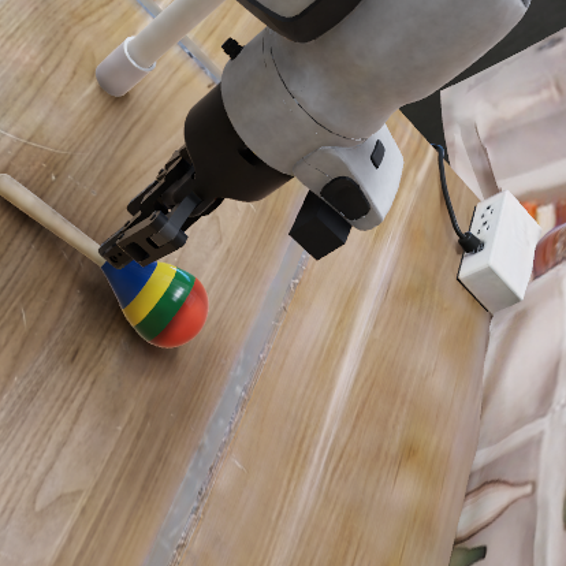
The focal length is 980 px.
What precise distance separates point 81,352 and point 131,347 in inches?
1.88

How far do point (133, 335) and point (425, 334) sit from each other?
14.99 inches

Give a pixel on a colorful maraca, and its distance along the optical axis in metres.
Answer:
(170,319), 0.718 metres

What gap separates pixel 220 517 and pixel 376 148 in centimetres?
31.7

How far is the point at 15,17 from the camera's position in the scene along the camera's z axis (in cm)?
79.1

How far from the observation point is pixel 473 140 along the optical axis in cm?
129.9

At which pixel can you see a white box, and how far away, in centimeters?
(492, 278), 109.1 centimeters

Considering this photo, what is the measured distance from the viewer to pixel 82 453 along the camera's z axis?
68.0 cm

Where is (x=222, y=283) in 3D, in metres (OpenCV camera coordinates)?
(-0.054, 0.000, 0.844)

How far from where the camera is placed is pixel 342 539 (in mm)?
829

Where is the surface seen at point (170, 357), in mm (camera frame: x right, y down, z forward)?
(-90, 59, 770)

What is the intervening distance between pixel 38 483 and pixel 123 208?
0.812 feet

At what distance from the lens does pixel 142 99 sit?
862 millimetres

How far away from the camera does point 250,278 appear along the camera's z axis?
87.2cm

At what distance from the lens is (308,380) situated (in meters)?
0.874

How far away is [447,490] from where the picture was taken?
0.954 meters
